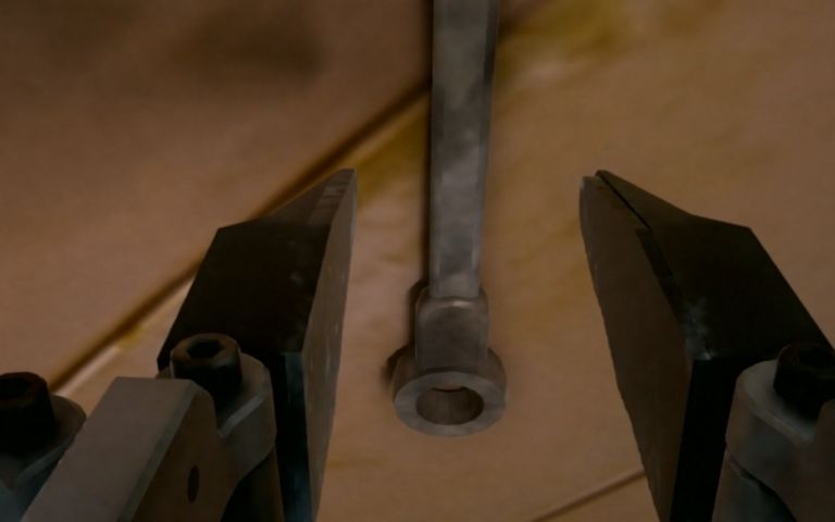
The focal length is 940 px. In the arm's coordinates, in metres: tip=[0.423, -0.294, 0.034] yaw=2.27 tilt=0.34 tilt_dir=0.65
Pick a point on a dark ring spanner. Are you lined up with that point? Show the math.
Dark ring spanner: at (469, 100)
Where the gripper would land: (466, 76)
Gap right in the picture: about 0.001 m
Gap up in the picture: about -0.005 m
Picture right, in the arm's axes = (cos(yaw), sin(yaw)) = (cos(2.27), sin(2.27)) = (-0.644, 0.765)
Picture up, in the arm's axes = (-sin(yaw), cos(yaw)) = (-0.765, -0.644)
Move = gap right * picture right + gap up * picture up = 0.001 * (-0.644, 0.765) + (-0.005) * (-0.765, -0.644) = (0.003, 0.004) m
New position = tip + move = (0.423, -0.294) + (0.003, 0.004) = (0.426, -0.290) m
Distance to move = sqrt(0.003^2 + 0.004^2) = 0.005 m
Lined up (within 0.02 m)? 0.005 < 0.02, so yes
